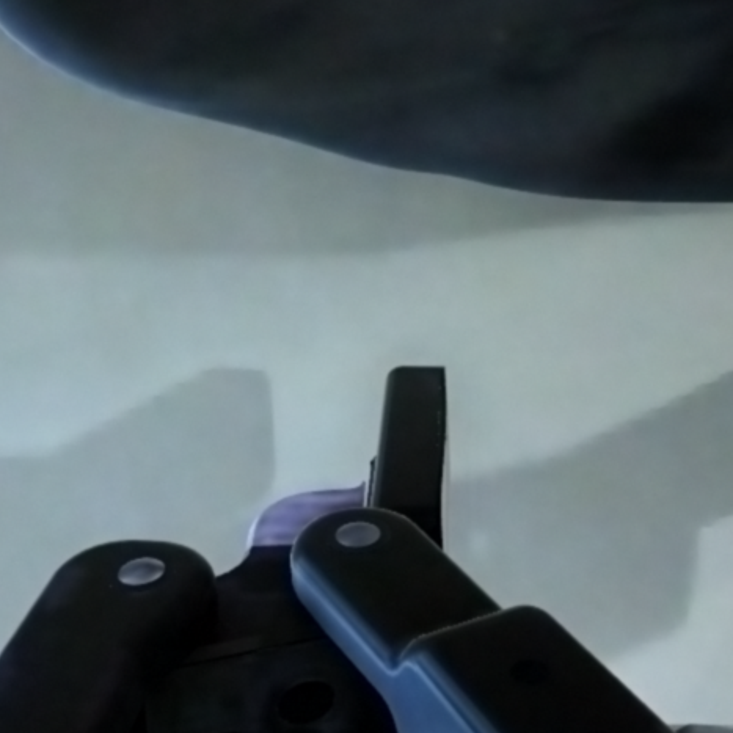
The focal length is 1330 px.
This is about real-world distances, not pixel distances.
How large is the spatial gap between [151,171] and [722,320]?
3.27 inches

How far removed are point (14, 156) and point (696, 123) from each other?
0.115 meters

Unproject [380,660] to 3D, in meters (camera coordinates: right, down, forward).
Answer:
(0.001, 0.023, 0.103)

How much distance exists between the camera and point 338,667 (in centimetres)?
11.7

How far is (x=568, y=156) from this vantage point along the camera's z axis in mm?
109

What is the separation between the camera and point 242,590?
0.121 metres

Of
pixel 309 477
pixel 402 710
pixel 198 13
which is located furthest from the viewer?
pixel 309 477

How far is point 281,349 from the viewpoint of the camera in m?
0.199

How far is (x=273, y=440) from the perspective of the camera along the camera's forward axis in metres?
0.206

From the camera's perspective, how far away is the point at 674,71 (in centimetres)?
10.0

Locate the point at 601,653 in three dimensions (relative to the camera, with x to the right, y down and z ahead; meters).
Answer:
(0.039, 0.047, 0.215)

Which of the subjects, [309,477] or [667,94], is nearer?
[667,94]

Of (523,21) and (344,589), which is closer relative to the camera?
(523,21)

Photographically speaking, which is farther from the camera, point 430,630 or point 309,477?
point 309,477

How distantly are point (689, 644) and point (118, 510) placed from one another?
0.095 metres

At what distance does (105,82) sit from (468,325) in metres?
0.120

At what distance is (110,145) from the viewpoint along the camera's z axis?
0.189 meters

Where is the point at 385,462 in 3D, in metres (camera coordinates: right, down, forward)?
(0.002, 0.010, 0.137)

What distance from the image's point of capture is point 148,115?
0.186m

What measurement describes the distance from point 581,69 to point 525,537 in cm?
11.9

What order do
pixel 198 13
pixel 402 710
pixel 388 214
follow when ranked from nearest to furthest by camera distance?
pixel 198 13 < pixel 402 710 < pixel 388 214

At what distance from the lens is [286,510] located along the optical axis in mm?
134

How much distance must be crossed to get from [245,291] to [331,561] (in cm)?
8.6
